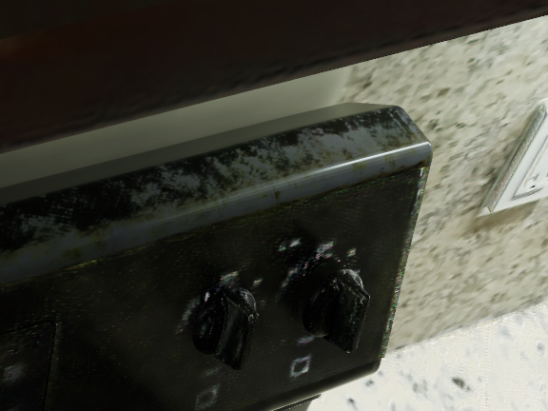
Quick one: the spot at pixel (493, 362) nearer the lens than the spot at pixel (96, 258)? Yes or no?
no

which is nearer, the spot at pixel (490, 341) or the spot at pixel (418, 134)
the spot at pixel (418, 134)

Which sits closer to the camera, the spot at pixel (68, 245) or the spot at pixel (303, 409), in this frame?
the spot at pixel (68, 245)

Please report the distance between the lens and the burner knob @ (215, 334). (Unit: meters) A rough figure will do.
1.3 meters

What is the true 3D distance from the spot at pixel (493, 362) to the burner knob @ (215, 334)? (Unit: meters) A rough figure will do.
0.5 meters

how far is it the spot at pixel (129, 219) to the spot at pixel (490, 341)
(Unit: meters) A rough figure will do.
0.6 meters

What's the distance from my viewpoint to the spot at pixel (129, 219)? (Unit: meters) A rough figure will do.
1.2 meters

